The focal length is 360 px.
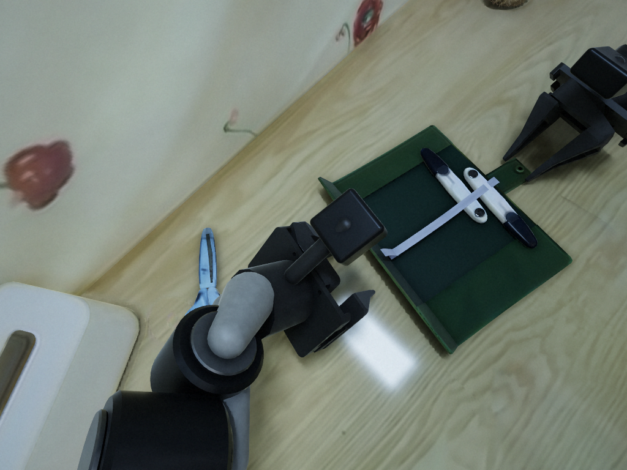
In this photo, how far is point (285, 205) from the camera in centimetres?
44.0

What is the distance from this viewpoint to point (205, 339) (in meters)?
0.21

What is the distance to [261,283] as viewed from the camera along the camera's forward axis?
0.837 ft

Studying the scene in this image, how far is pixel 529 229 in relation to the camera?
38.9cm

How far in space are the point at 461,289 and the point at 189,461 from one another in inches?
12.14

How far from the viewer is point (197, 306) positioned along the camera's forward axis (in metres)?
0.40

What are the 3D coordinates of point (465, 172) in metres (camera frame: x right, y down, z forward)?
(0.179, -0.074, 0.421)

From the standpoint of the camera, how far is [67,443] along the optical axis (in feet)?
1.06

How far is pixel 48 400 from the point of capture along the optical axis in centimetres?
30.2

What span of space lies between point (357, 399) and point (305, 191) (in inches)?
9.54

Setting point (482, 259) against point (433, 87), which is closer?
point (482, 259)

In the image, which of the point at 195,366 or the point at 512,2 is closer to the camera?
the point at 195,366

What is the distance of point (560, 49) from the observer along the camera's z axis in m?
0.49

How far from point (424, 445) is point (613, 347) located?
0.21 metres

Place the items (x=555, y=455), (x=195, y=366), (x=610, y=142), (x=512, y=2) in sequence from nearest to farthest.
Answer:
(x=195, y=366)
(x=555, y=455)
(x=610, y=142)
(x=512, y=2)

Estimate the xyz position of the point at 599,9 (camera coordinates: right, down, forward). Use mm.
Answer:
(408, -321, 506)

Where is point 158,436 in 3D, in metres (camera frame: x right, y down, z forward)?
(-0.070, 0.090, 0.159)

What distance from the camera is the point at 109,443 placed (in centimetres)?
15.0

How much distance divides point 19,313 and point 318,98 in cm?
41.9

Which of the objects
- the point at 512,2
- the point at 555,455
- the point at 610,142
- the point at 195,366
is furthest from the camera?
the point at 512,2

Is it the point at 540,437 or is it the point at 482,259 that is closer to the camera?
the point at 540,437

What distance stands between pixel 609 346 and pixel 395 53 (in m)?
0.44

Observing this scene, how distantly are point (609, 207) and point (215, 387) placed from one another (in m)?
0.45
